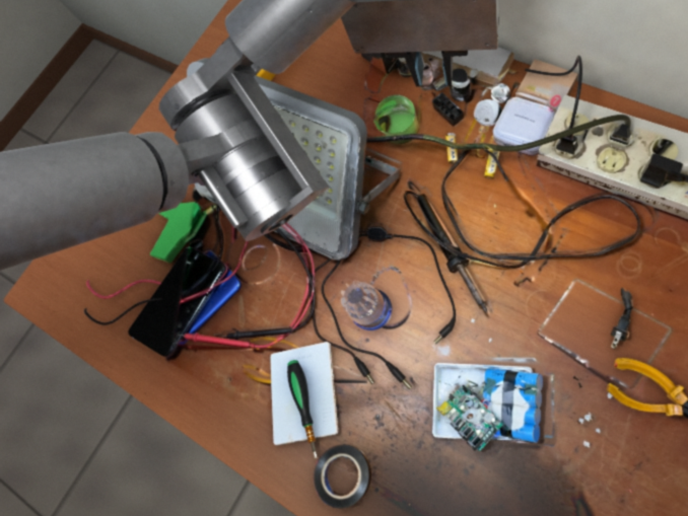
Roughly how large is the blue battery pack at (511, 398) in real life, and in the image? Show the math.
True span ~ 7.3 cm
Edge pixels: (509, 437), (514, 371)
Span in pixels = sqrt((514 - 509)**2 + (437 - 371)**2) = 66 px
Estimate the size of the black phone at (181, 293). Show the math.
True span ~ 14.4 cm
Edge pixels: (146, 346), (207, 255)
Span in pixels = sqrt((207 - 146)**2 + (346 - 255)**2) = 110 px
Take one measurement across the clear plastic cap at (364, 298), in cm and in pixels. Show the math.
True span ~ 4.7 cm
Edge pixels: (348, 315), (375, 288)
Span in pixels = sqrt((375 - 348)**2 + (315 - 288)**2) = 38 px
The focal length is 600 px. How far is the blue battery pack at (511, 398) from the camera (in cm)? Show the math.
Distance = focal length * true span / span in pixels = 600 * 7.3 / 66 = 66.4 cm
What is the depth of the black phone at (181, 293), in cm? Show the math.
Distance = focal length * true span / span in pixels = 600 * 14.4 / 110 = 78.5 cm
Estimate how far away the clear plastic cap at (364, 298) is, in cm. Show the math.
Distance = focal length * true span / span in pixels = 600 * 4.7 / 38 = 74.2 cm
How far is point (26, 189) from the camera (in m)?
0.33
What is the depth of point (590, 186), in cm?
80.9
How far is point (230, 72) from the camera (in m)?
0.48
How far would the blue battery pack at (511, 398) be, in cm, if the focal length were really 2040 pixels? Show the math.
Distance = focal length * true span / span in pixels = 2040 * 7.3 / 66 = 225.6 cm
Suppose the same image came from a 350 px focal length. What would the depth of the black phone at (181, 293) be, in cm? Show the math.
Distance = focal length * true span / span in pixels = 350 * 14.4 / 110 = 45.8 cm
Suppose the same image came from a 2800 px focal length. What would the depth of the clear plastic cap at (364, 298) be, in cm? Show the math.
Distance = focal length * true span / span in pixels = 2800 * 4.7 / 38 = 346.3 cm
